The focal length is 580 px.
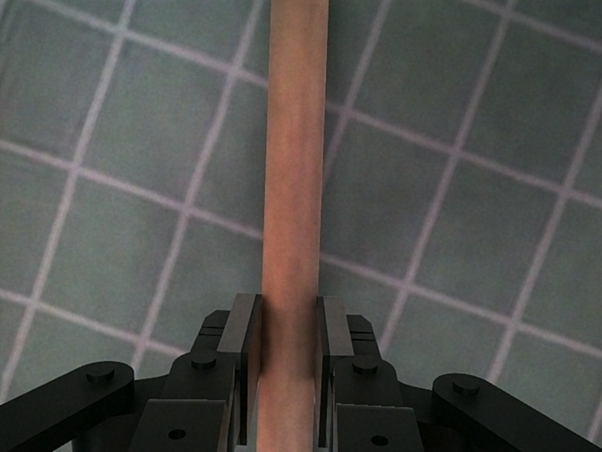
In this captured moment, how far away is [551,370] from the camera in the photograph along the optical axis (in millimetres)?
192

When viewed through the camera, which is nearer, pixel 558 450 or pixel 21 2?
pixel 558 450

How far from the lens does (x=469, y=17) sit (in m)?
0.183

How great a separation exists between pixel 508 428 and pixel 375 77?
12.1 cm

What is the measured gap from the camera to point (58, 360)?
0.624 feet

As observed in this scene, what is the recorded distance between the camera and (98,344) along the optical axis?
7.47 inches

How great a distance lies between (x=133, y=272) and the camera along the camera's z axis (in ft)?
0.618

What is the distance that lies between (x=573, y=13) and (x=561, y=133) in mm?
38

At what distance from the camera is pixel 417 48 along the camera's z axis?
184 mm

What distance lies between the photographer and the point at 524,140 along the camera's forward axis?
0.612ft

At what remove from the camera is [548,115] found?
18.6cm

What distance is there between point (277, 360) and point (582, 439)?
0.077 meters

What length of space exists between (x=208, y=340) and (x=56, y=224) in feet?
0.274

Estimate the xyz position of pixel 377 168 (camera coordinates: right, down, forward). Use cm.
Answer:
(2.5, -1.9, 18.7)

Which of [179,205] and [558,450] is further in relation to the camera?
[179,205]

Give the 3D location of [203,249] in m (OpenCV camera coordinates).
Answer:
(-0.032, 0.008, 0.187)
